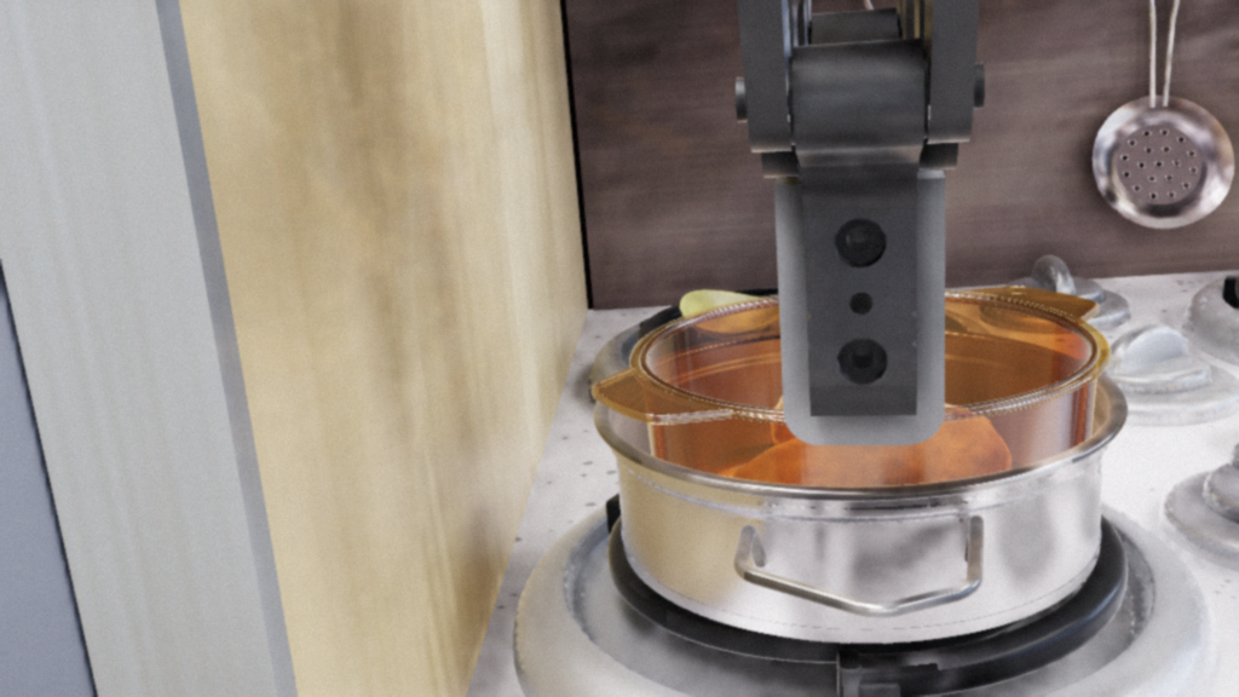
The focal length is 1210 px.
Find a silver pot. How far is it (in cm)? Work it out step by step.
Pixel: (1052, 526)
Edges: (622, 528), (1100, 502)
Size in the image = √((1100 − 622)² + (528 − 502)²) = 479 px
Real size ≈ 8.2 cm
Distance = focal length × real size / size in the image = 1210 × 8.2 / 479 = 20.7 cm
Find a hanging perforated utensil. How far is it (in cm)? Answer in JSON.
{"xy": [1112, 186], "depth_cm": 47.0}
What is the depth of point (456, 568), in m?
0.23
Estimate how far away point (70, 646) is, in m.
0.14
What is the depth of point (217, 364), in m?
0.12
